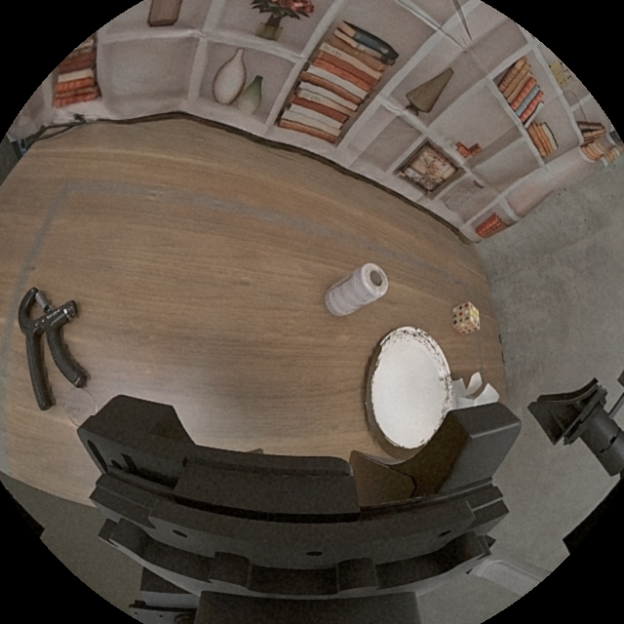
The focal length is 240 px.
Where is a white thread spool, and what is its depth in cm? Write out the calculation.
Pixel: (342, 301)
Endpoints: (347, 276), (364, 304)
Size in pixels = √((364 − 347)² + (304 − 276)²) = 33 px
True size ≈ 4.8 cm
Distance = focal length × true size ÷ size in pixels = 240 × 4.8 ÷ 33 = 34.9 cm
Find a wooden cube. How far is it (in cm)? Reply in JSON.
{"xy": [463, 315], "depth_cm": 53.8}
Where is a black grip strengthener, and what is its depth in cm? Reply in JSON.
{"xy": [60, 356], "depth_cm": 17.1}
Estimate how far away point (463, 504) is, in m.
0.024
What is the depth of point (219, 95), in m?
0.318
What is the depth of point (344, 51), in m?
0.244
